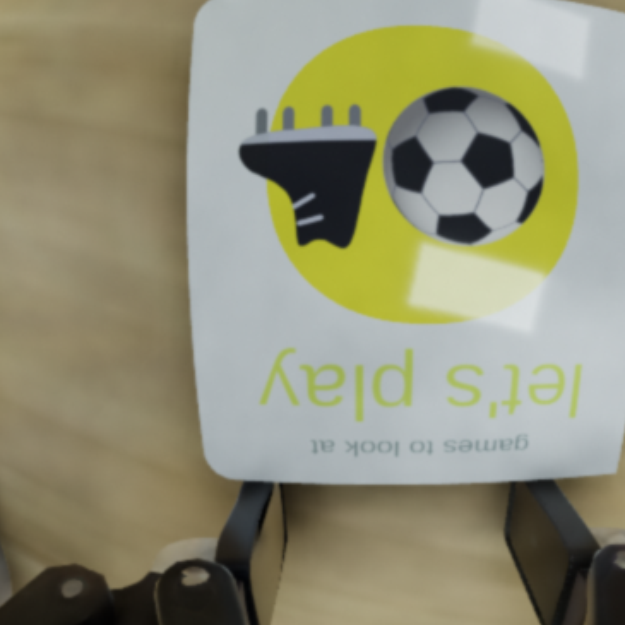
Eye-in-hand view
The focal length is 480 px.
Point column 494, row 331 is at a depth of eighty-five millimetres.
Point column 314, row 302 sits eighty-eight millimetres from the camera.
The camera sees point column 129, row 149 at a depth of one hundred one millimetres.
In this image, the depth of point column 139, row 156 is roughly one hundred one millimetres.
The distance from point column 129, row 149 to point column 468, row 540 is one hundred twenty-four millimetres.
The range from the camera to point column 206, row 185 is eighty-seven millimetres.
